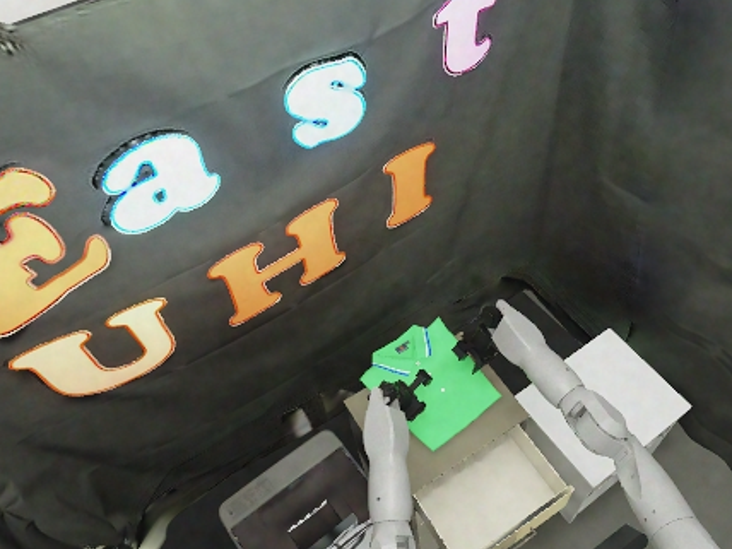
Q1. Between the surface at <647, 512> and the surface at <553, 481>, what's the distance?
A1. 0.51 m.

Q2. Work out how far the surface at <580, 496> is from the camera's viewpoint.
A2. 2.29 m.

Q3. How far back is the surface at <324, 440> relative to the surface at <553, 481>, as seen by the camera?
A3. 0.29 m.

Q4. Along the viewing direction, how far away is the surface at <647, 512>?
A4. 1.36 m.

Q5. How far away does the surface at <243, 496> sit from the point where this was shot?
A5. 2.06 m.

Q6. From this vantage point, how far off is the surface at <546, 363>?
A6. 1.63 m.

Q7. Does the surface at <305, 536> fall at a range of less than 1 m from the camera? Return a boolean.
A7. False

